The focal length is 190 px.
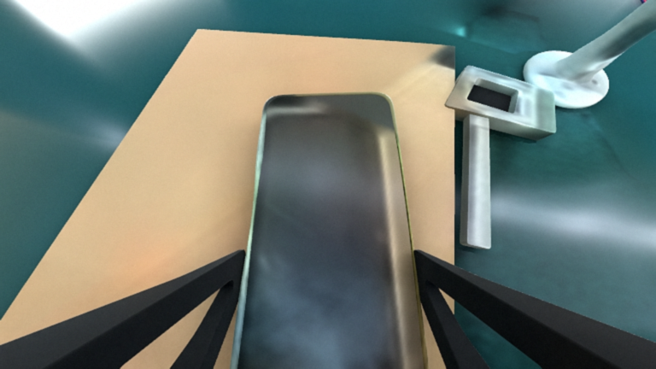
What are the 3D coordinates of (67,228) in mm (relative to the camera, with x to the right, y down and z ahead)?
(-182, 31, 133)

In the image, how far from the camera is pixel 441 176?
0.141 m

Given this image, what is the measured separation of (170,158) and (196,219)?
2.25 inches

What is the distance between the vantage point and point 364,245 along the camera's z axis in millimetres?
98

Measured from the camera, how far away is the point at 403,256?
0.097 meters

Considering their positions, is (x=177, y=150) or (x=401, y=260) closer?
(x=401, y=260)

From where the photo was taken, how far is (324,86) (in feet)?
0.555

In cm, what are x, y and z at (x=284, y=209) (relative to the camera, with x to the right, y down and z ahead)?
(-2.3, 1.4, 10.4)

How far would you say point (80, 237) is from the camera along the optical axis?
13.0cm

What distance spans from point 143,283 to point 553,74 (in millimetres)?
358

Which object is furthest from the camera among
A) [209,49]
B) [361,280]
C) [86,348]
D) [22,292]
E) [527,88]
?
[209,49]

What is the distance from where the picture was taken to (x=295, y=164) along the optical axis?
0.113 m

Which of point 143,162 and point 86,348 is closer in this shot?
point 86,348

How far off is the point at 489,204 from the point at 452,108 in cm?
8.2

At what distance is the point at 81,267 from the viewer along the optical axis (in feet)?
0.407

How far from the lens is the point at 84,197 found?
140 millimetres

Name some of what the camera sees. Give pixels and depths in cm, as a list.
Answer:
- white phone stand [561, 74]: 16.7 cm
- white rectangular housing [524, 102]: 15.8 cm
- long white bar [470, 230]: 12.9 cm

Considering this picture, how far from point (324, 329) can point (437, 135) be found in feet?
0.500
